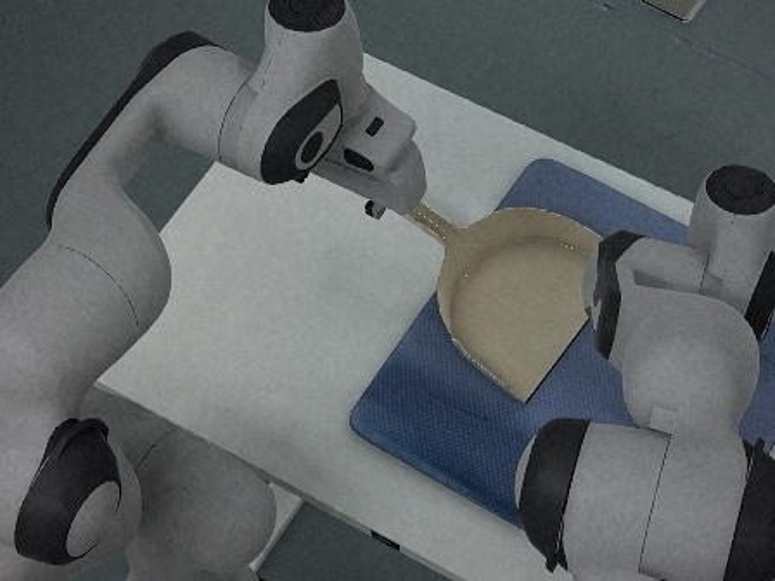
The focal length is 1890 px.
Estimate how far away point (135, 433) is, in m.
1.80
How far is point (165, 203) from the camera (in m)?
3.18
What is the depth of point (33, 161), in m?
3.24
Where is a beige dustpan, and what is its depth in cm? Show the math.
Position in the image: (530, 312)
Opposite edges: (447, 329), (536, 209)
Size in pixels = √((536 - 447)² + (329 - 209)²) = 149 px
Actual size ≈ 17.8 cm
Depth = focal length · actual size / size in pixels = 1890 · 17.8 / 149 = 225.8 cm
